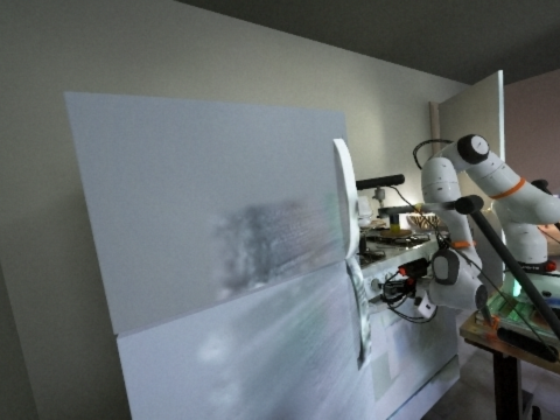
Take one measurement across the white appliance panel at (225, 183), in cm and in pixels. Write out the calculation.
Physical size ≈ 67.9 cm
Edges: (88, 213), (351, 157)
Size in pixels = √((351 − 88)² + (213 − 157)²) = 269 px
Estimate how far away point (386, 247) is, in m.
1.228
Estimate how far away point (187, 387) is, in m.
0.538
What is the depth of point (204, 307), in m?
0.570
